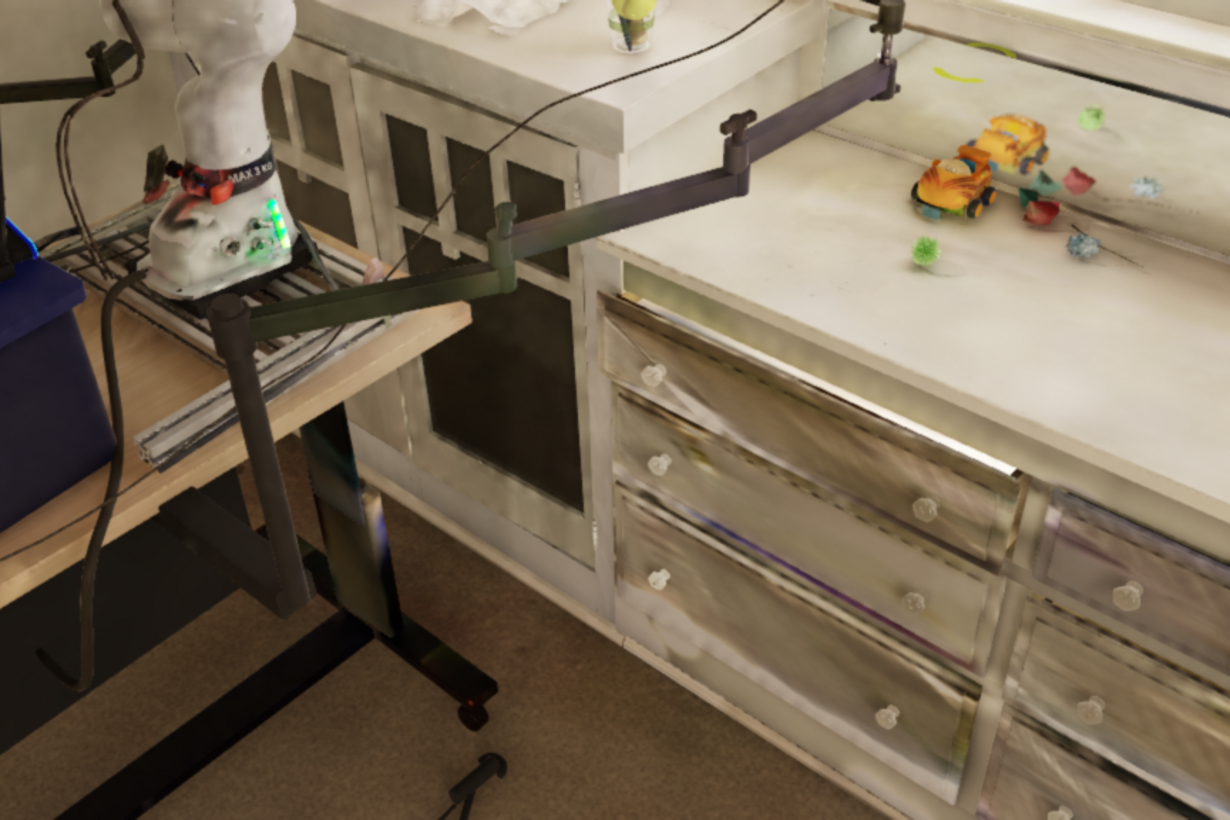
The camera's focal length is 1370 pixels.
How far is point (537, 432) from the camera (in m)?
2.369
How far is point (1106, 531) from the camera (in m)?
1.576
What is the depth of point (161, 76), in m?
2.610
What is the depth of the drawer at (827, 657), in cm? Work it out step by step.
Physical size: about 64.6 cm
Opposite edges: (616, 526), (969, 746)
Size in pixels = sqrt((969 - 616)^2 + (746 - 526)^2) = 416 px
Distance from the camera = focal length * physical size / size in pixels = 1370 * 64.6 / 416 = 212.7 cm
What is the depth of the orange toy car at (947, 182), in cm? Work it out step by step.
Physical size: about 10.4 cm
Opposite edges: (914, 184), (990, 181)
Size in pixels = sqrt((990 - 914)^2 + (184 - 181)^2) = 76 px
Distance from the camera = focal length * physical size / size in pixels = 1370 * 10.4 / 76 = 187.5 cm
